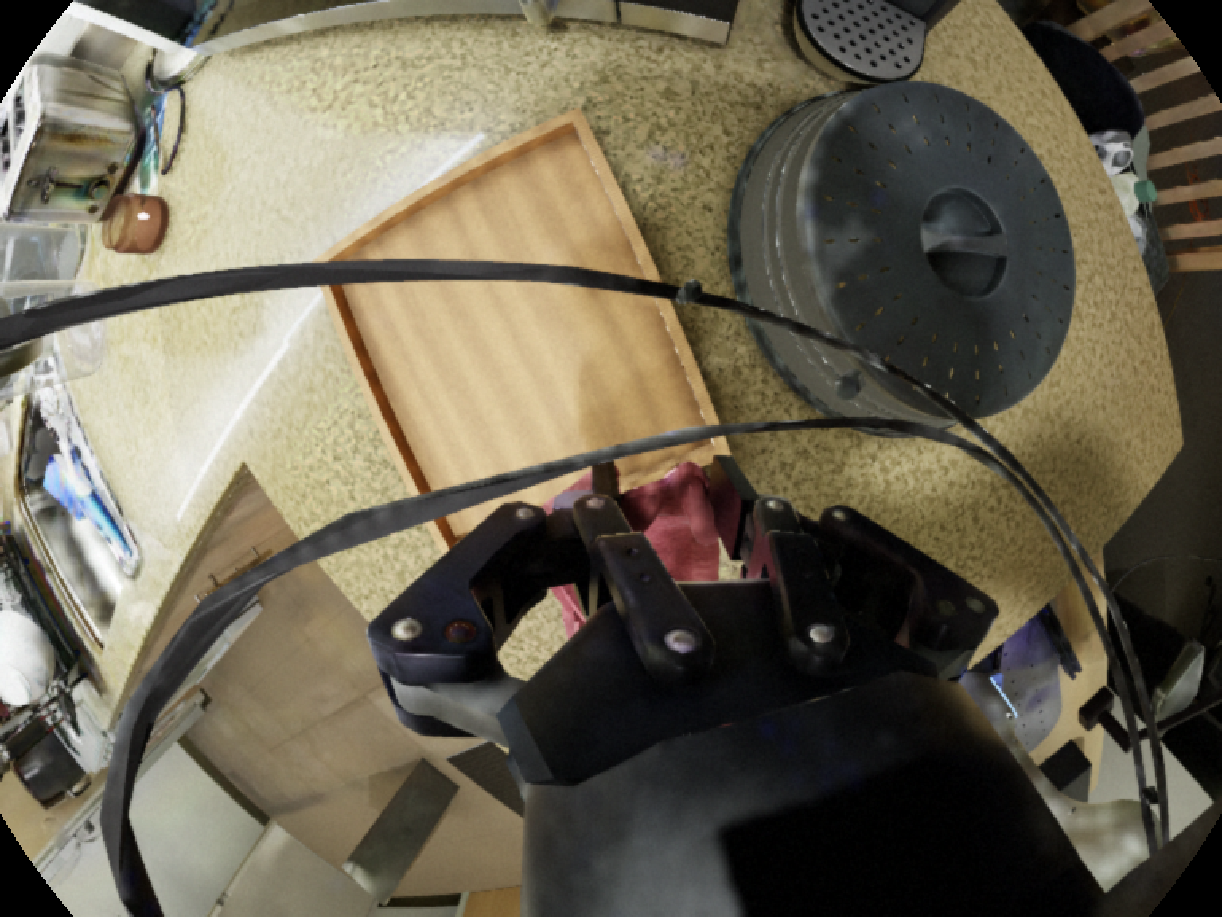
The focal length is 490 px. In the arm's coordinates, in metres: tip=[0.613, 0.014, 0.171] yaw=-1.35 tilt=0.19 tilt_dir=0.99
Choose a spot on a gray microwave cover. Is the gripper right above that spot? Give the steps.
Gray microwave cover: at (977, 252)
Where the gripper would land: (654, 409)
Error right in the picture ≈ 0.192 m
Error up in the picture ≈ 0.123 m
Picture right, in the arm's axes = (cos(yaw), sin(yaw)) = (cos(-1.35), sin(-1.35)) = (0.219, -0.976)
Picture up, in the arm's axes = (-sin(yaw), cos(yaw)) = (0.976, 0.219)
Move = error right * picture right + error up * picture up = 0.192 * (0.219, -0.976) + 0.123 * (0.976, 0.219) = (0.162, -0.160) m
Target = tip + move = (0.613, 0.014) + (0.162, -0.160) = (0.775, -0.146) m
Distance to move = sqrt(0.162^2 + (-0.160)^2) = 0.228 m
Lined up (within 0.02 m)? 0.228 >= 0.02, so no
